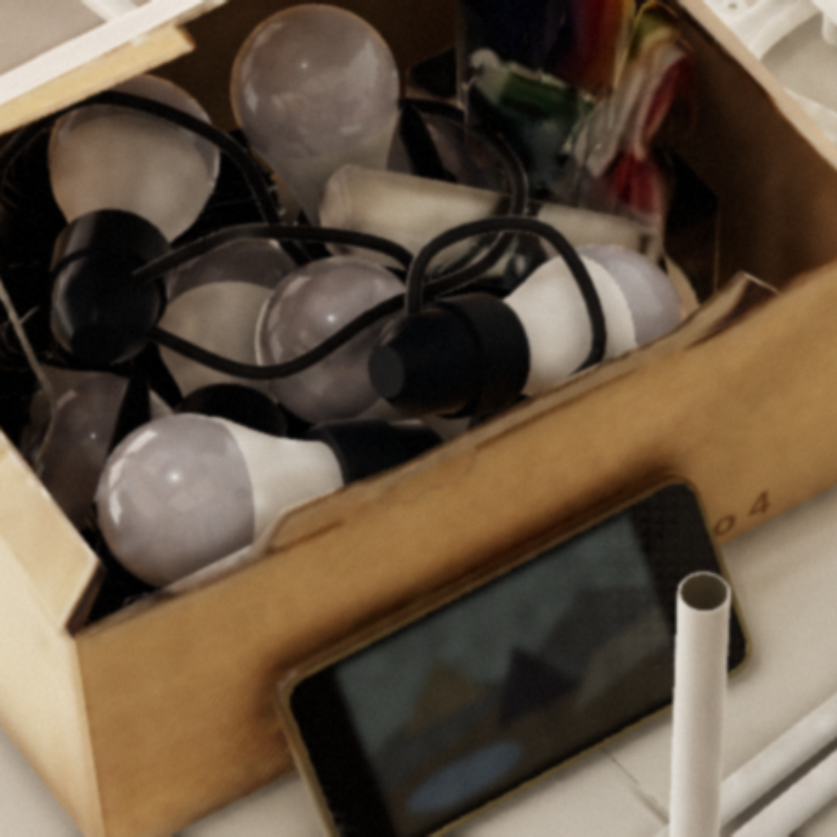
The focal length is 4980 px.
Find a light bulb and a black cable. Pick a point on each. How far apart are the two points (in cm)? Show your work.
Light bulb: pixel (311, 58), depth ≈ 172.9 cm
Black cable: pixel (201, 353), depth ≈ 166.6 cm
Offset across the image ≈ 10.9 cm
Depth offset = 172.9 − 166.6 = 6.3 cm
Straight-line distance = √(offset across the image² + depth offset²) = √(10.9² + 6.3²) = 12.6 cm
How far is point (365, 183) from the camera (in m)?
1.73
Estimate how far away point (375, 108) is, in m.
1.74
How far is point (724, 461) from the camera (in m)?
1.76
